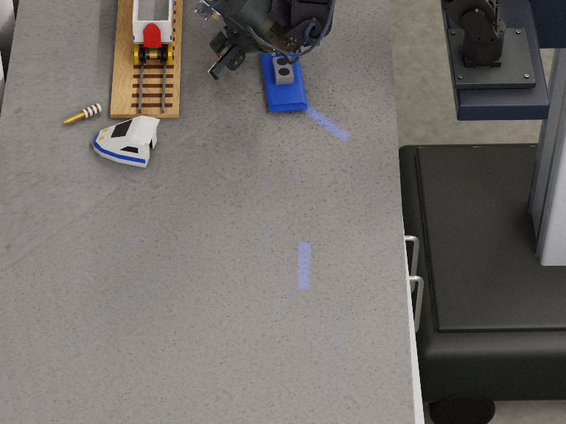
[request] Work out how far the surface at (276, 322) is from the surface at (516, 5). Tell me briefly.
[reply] That's roughly 2.2 feet.
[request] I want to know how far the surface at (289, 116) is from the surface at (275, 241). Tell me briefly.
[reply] They're about 0.9 feet apart.
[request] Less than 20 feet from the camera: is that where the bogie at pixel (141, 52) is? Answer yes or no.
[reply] Yes
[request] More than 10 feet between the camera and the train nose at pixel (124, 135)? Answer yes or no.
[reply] No
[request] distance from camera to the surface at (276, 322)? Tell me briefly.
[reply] Estimated at 7.8 feet.
